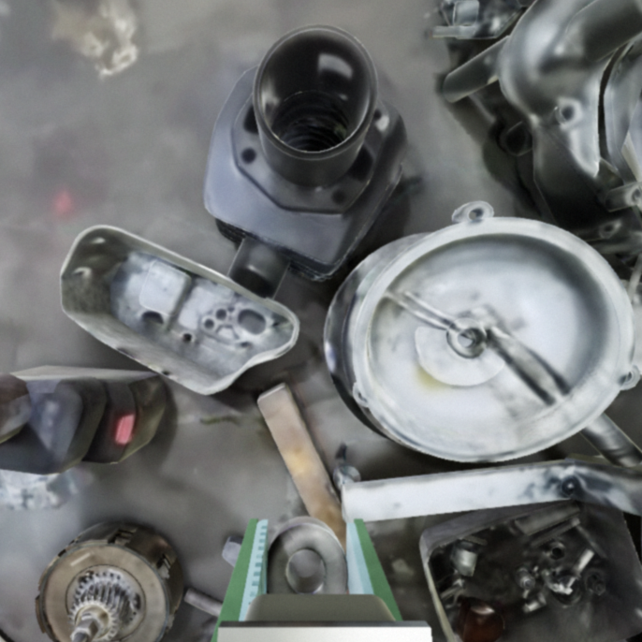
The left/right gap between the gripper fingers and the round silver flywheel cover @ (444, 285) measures 89 millimeters to the right.
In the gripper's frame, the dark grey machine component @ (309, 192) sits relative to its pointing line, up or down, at 176 millimeters up.
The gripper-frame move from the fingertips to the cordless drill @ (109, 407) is 154 millimeters to the left, 18 millimeters up and 143 millimeters forward.
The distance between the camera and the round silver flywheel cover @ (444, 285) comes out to 222 millimeters.
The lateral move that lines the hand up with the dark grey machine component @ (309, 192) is 5 millimeters to the right.
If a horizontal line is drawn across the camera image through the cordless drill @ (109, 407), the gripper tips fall below it.
